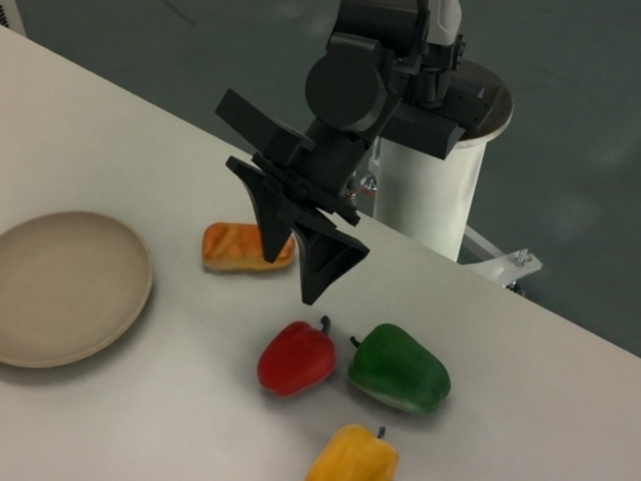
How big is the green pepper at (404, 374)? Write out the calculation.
True size ≈ 11.1 cm
Opposite edges: (349, 338), (442, 399)
Apparent size = sqrt((442 - 349)^2 + (399 - 338)^2) = 111 px
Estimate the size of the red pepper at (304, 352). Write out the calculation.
True size ≈ 8.4 cm
Opposite edges: (256, 375), (331, 340)
Apparent size = sqrt((331 - 256)^2 + (375 - 340)^2) = 83 px
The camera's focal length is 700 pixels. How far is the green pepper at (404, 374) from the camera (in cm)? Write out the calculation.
Distance = focal length * true size / apparent size = 700 * 11.1 / 111 = 70.0 cm
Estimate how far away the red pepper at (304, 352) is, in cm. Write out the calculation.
Distance = focal length * true size / apparent size = 700 * 8.4 / 83 = 70.8 cm
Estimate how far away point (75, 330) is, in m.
0.781
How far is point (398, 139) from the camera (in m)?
1.083
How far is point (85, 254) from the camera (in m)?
0.857
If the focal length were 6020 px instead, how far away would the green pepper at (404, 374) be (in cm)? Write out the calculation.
Distance = focal length * true size / apparent size = 6020 * 11.1 / 111 = 602.0 cm
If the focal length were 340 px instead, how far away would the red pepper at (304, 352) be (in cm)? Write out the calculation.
Distance = focal length * true size / apparent size = 340 * 8.4 / 83 = 34.4 cm
